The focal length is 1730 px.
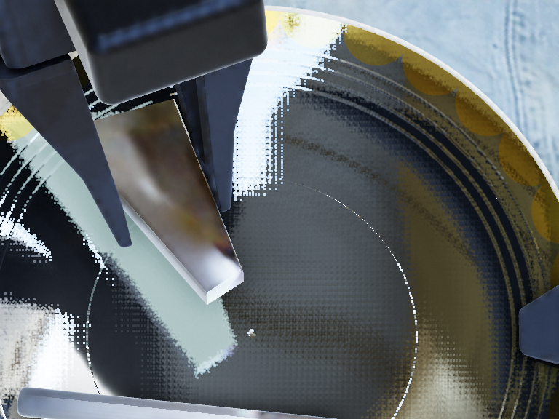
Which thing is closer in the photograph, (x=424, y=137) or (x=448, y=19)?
(x=424, y=137)

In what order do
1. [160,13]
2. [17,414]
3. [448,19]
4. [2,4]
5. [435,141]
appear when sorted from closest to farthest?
[160,13] < [2,4] < [17,414] < [435,141] < [448,19]

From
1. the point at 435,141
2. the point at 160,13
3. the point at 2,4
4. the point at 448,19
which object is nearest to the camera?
the point at 160,13

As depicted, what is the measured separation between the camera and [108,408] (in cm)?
51.9

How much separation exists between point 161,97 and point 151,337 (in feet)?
0.26

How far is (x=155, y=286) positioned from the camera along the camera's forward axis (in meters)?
0.55

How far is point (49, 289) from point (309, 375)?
0.283 ft

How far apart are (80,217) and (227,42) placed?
17.4 centimetres

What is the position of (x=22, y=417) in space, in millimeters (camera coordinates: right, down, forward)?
(-78, 63, 526)

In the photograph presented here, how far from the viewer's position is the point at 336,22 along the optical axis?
0.56m

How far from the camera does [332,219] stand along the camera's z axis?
1.837 feet

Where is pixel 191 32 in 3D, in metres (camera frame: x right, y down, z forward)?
(-0.019, -0.039, 0.384)

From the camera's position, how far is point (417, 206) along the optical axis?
1.832ft

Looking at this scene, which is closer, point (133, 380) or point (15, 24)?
point (15, 24)

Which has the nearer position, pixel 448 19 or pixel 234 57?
pixel 234 57

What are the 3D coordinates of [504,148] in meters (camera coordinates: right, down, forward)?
(0.072, -0.020, 0.551)

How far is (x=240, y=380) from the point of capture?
542 millimetres

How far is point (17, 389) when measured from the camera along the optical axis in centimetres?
52.9

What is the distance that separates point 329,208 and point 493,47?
186 millimetres

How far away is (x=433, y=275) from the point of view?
55.2cm

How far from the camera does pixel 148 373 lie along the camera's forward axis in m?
0.54

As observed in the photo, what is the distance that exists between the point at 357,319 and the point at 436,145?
0.06 metres

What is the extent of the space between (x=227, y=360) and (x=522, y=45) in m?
0.24
